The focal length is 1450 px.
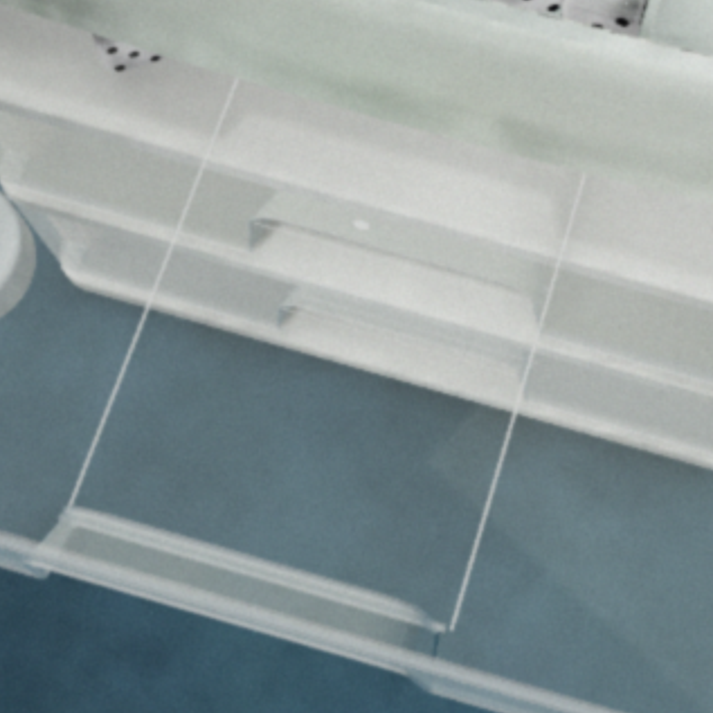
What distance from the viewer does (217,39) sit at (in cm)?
23.6

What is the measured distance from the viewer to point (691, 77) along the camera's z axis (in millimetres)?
207

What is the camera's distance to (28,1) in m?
0.247

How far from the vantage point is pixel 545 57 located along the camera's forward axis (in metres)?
0.213
